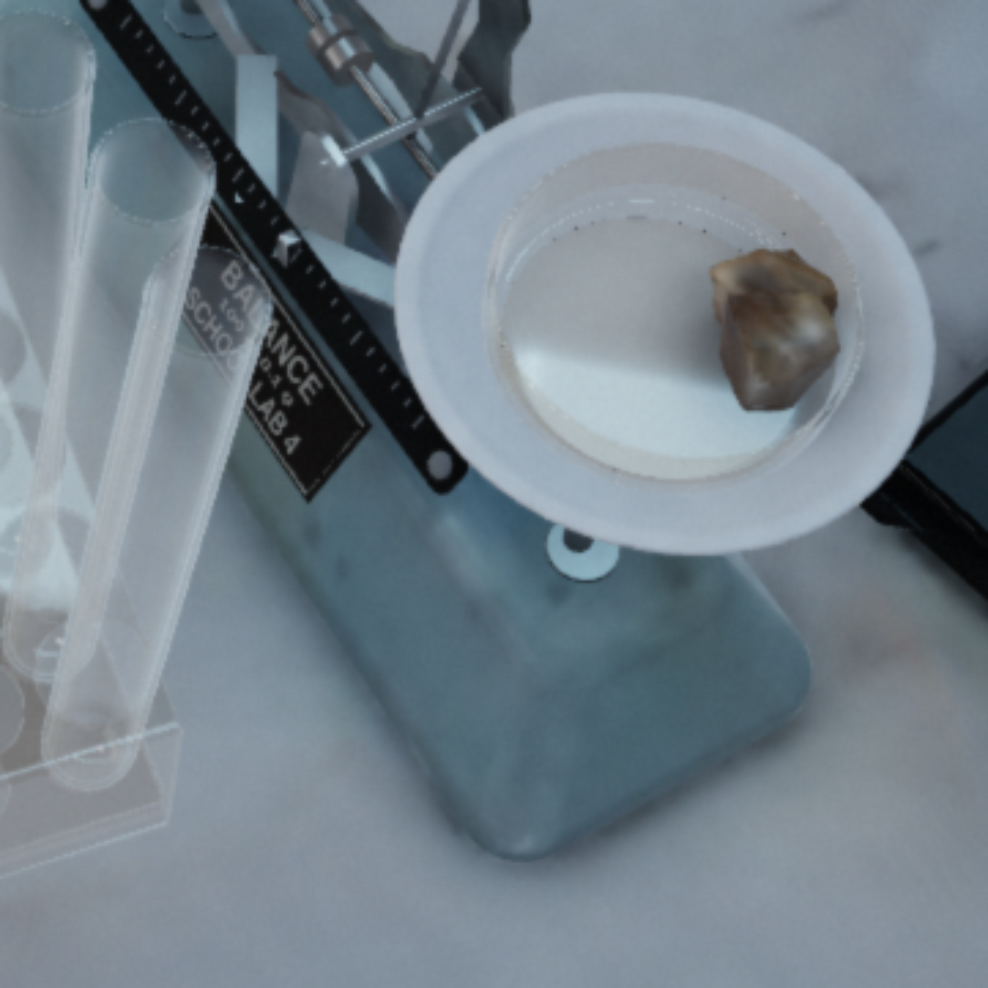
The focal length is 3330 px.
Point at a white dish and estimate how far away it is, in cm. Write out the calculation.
Location: (636, 288)
Opposite edges: (482, 317), (864, 317)
Span in the image = 864 − 482 = 382 px
True span ≈ 6.0 cm
Depth = focal length × true span ÷ span in the image = 3330 × 6.0 ÷ 382 = 52.3 cm
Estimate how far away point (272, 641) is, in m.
0.592
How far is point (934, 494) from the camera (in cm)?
60.0
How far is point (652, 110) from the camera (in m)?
0.526
